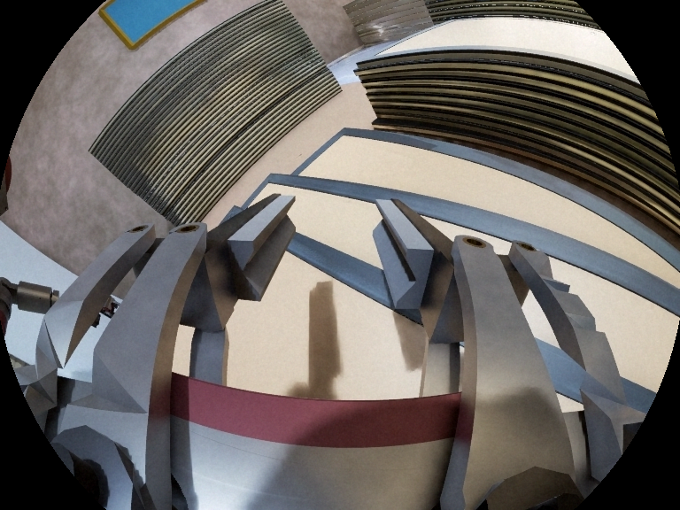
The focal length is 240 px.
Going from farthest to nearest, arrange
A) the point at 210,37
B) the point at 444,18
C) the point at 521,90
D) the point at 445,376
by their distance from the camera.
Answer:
the point at 210,37 → the point at 444,18 → the point at 521,90 → the point at 445,376

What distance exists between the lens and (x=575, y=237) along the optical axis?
0.105 m

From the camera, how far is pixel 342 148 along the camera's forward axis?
0.985 feet

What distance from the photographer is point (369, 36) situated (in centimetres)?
93.2

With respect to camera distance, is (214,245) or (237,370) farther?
(237,370)

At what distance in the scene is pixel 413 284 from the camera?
0.064 meters

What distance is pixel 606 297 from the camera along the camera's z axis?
2.76 inches

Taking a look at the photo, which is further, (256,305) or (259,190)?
(259,190)

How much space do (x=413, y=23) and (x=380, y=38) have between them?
236 millimetres

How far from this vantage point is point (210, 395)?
0.061ft

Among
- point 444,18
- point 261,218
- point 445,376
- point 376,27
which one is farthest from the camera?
point 376,27

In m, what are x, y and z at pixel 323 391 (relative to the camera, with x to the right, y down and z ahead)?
(-0.009, 0.075, 0.117)

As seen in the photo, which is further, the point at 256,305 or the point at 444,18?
the point at 444,18

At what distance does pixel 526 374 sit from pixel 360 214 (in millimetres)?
184

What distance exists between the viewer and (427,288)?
62mm

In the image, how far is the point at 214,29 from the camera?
0.316m

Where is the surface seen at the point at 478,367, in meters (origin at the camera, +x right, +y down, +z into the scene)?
(0.013, 0.011, 0.018)

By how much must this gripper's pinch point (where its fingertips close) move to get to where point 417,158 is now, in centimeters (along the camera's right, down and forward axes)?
(8.1, -7.7, 9.9)

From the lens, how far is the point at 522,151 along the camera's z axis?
0.611 feet

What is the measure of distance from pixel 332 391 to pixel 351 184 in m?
0.178

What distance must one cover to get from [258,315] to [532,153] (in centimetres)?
30.6

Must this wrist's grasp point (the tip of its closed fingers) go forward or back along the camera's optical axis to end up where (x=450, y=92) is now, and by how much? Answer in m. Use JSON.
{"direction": "forward", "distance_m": 0.087}

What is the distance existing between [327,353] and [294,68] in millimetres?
659

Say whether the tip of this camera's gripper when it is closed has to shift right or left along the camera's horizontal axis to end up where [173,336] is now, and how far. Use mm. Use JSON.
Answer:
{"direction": "left", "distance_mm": 18}

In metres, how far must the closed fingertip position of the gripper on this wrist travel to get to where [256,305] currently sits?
0.107

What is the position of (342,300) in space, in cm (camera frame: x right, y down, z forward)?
(0.1, 2.8, 14.4)

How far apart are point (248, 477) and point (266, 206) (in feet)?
0.296
